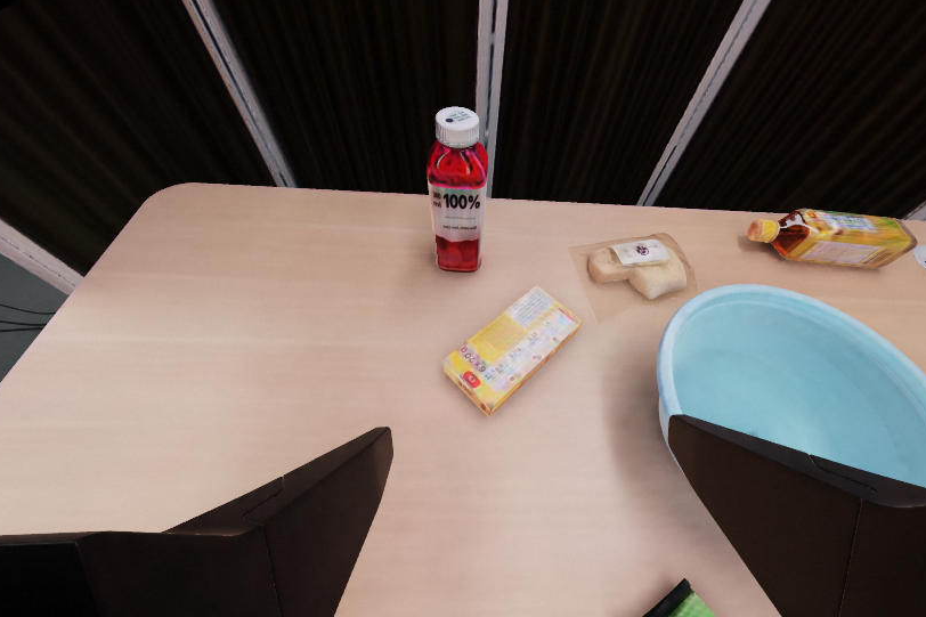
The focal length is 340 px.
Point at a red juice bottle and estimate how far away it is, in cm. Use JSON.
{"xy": [460, 187], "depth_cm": 33.7}
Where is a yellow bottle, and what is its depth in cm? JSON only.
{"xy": [878, 242], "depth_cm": 47.0}
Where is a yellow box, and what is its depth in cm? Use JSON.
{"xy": [529, 317], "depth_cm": 38.9}
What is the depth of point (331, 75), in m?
0.698
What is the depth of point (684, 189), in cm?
105.1
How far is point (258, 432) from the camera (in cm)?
32.9
